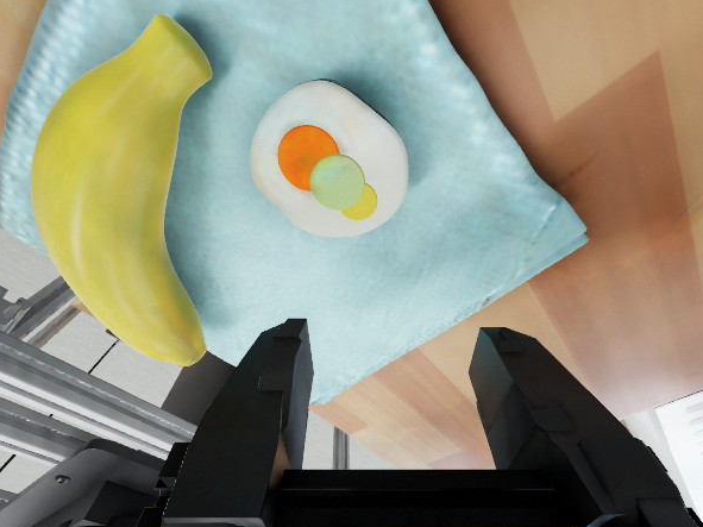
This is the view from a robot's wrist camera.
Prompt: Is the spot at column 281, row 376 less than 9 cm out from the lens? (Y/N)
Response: Y

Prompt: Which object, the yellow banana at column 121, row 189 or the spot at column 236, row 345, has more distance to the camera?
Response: the spot at column 236, row 345

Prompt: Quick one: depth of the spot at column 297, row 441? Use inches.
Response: 2.7 in

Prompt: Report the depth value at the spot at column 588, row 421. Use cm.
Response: 5.7 cm

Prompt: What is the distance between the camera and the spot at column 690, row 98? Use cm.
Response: 9.9 cm

